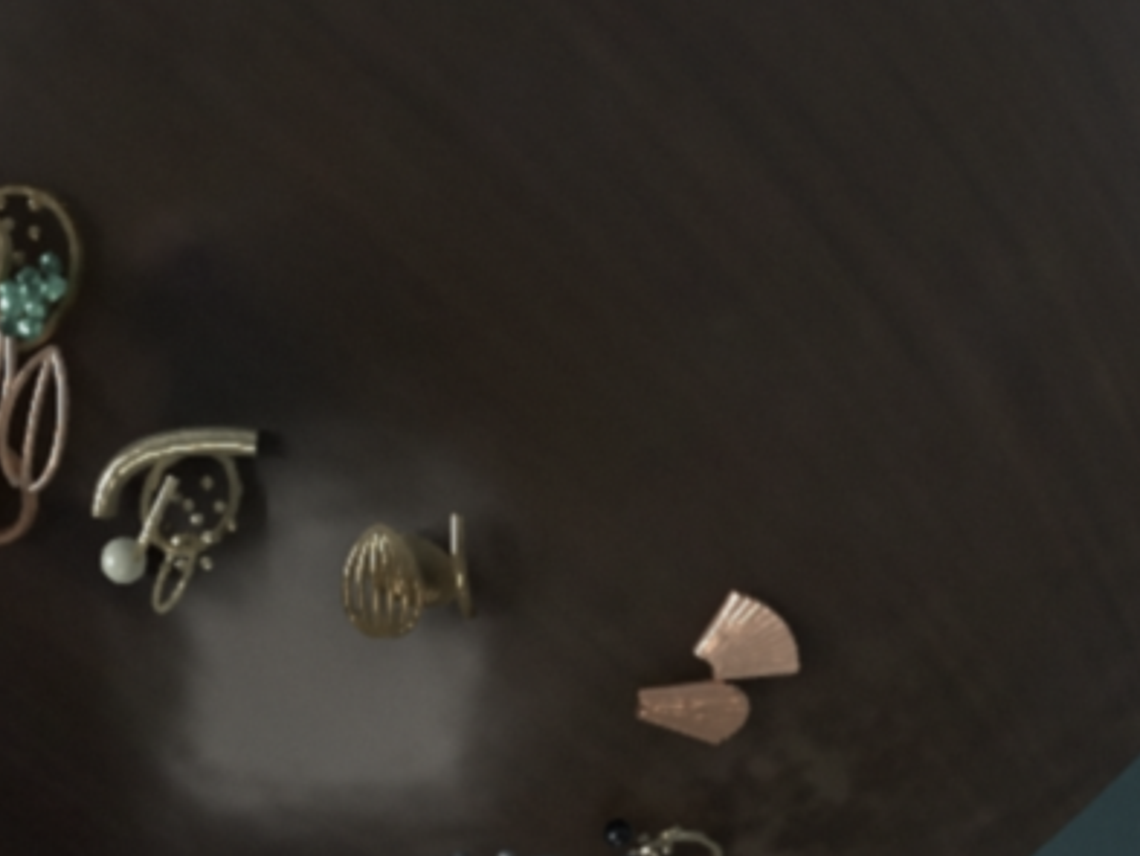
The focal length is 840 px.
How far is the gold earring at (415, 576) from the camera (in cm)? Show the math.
Actual size: about 2.0 cm
Edge pixels: (342, 585), (466, 570)
Size in pixels = sqrt((466 - 342)^2 + (585 - 570)^2) = 125 px
Depth = focal length * actual size / size in pixels = 840 * 2.0 / 125 = 13.4 cm
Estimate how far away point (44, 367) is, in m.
0.12
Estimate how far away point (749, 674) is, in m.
0.15
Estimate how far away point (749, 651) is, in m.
0.15
